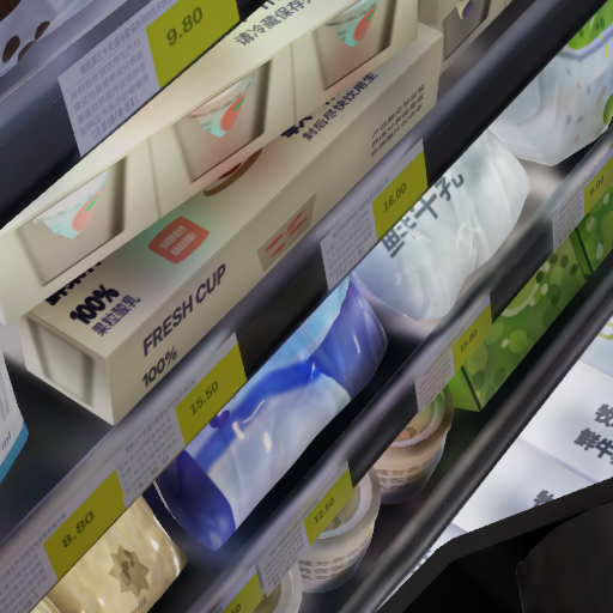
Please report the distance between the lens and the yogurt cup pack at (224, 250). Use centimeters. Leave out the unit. 73.8
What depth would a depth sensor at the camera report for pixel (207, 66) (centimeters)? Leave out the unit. 73.6
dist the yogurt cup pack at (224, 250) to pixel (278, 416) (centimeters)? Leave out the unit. 23.4
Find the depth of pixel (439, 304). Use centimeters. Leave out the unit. 105.3
